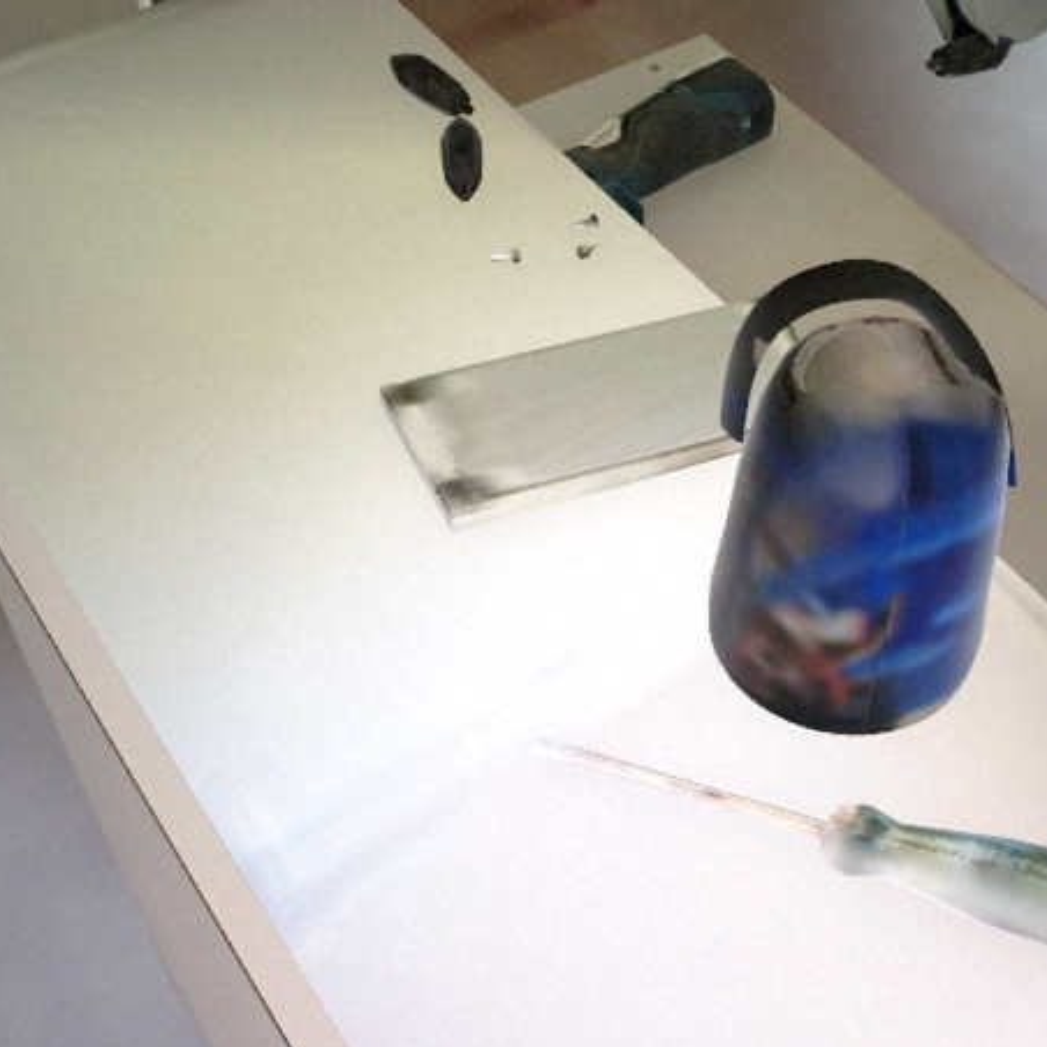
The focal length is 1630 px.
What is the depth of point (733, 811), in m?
0.53
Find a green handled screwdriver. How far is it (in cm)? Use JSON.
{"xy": [969, 867], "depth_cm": 50.5}
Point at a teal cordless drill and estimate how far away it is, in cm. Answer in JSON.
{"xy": [684, 116], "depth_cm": 96.7}
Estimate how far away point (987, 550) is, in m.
0.52
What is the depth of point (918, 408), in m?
0.49
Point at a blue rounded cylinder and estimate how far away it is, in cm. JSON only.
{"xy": [886, 642], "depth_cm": 52.8}
